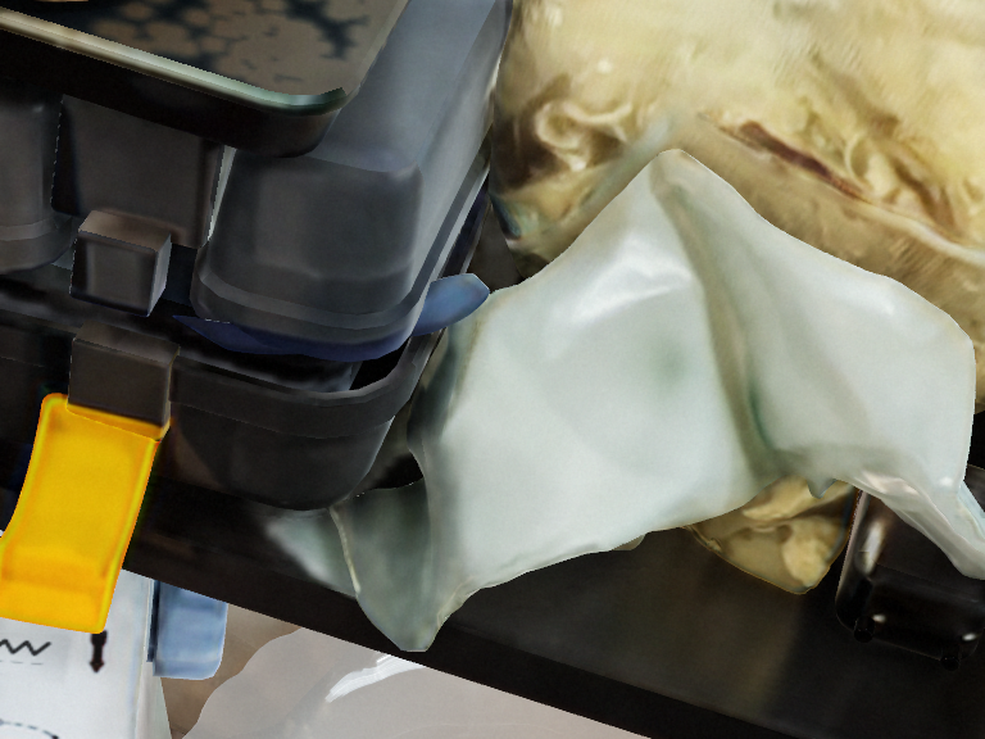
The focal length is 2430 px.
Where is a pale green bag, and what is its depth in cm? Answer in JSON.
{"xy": [575, 441], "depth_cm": 52.0}
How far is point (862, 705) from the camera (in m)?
0.542
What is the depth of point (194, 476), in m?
0.550
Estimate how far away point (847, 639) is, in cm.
55.6
